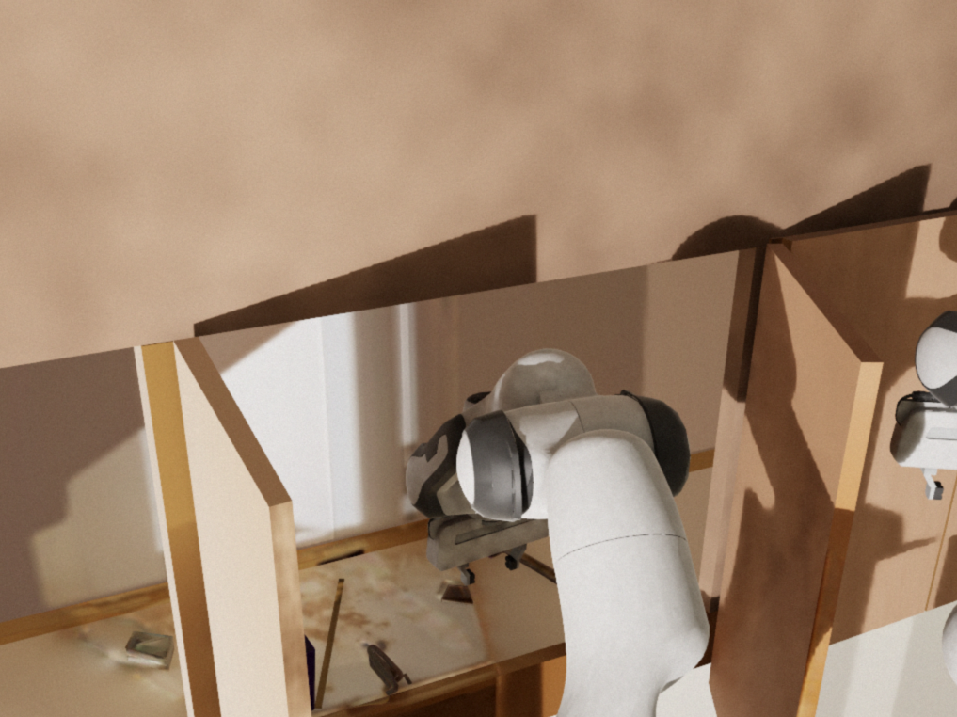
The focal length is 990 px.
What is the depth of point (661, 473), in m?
0.812
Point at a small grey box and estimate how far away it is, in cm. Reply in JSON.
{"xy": [135, 649], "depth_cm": 137.2}
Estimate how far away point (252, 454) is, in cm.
74.2
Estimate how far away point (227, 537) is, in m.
0.861
